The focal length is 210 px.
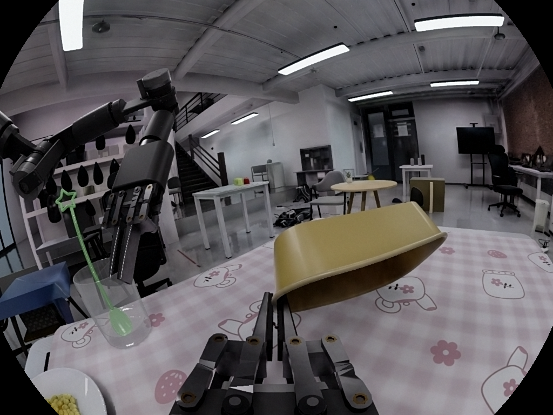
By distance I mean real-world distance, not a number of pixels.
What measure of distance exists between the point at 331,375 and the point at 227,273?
30.0 centimetres

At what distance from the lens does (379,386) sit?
0.11 metres

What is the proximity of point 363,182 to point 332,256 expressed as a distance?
188.6 centimetres

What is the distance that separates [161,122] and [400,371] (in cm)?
47.0

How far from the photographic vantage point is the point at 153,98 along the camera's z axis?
309mm

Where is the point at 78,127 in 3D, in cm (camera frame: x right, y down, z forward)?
(-40.3, -16.3, 26.0)

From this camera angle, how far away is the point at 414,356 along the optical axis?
0.424 ft

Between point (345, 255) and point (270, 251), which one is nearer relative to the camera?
point (345, 255)

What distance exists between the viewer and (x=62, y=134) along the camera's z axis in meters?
0.26

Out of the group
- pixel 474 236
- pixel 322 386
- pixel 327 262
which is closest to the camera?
pixel 322 386

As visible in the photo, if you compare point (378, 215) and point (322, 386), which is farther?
point (378, 215)

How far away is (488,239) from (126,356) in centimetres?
65.7

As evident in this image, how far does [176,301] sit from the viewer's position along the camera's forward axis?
0.907 ft

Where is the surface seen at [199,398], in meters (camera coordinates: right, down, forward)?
(-0.030, 0.074, 0.052)

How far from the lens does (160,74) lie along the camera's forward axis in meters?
0.28

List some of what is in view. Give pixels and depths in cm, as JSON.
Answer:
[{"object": "yellow rectangular container", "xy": [342, 246], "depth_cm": 12.9}, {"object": "green star-tipped stick", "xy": [76, 226], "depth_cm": 19.7}, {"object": "blue side table", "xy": [57, 290], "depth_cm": 60.4}, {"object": "clear drinking glass", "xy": [119, 316], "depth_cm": 16.3}, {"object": "round wooden table", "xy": [353, 187], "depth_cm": 163.0}]

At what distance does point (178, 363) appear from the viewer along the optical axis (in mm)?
159

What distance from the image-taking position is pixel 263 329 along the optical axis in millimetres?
112
